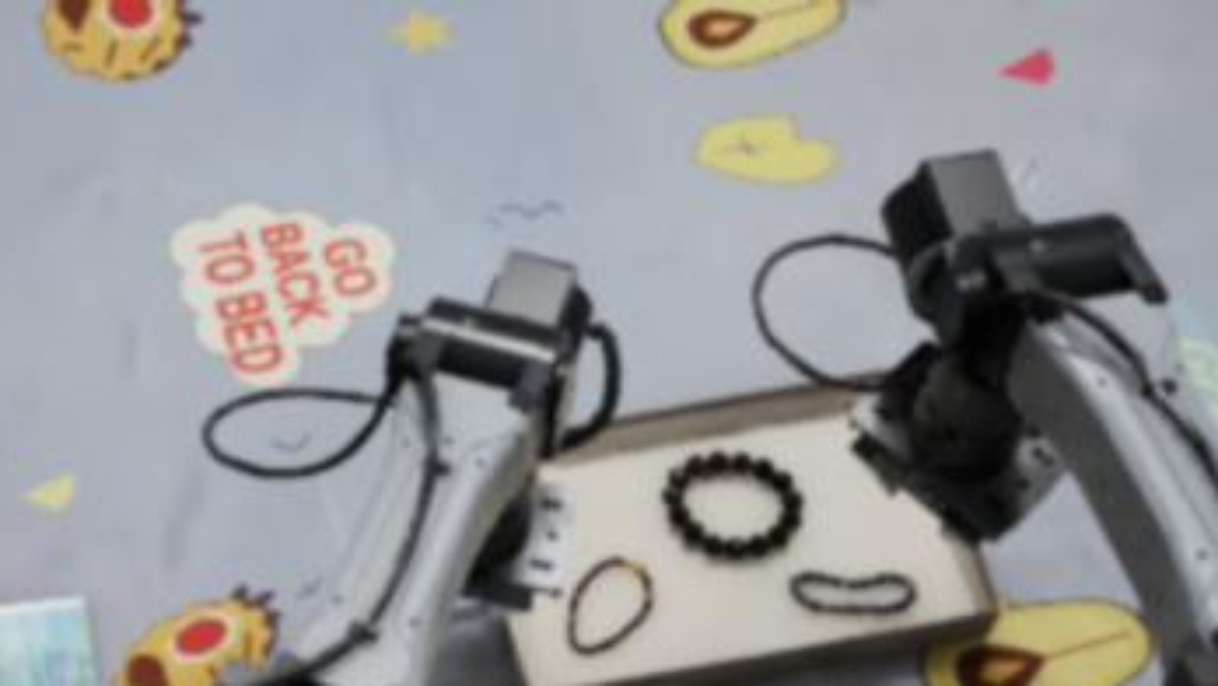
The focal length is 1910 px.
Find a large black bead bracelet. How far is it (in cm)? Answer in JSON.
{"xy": [768, 540], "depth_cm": 122.9}
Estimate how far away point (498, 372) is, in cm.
88.0
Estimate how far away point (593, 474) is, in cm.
127.6
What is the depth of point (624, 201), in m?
1.42
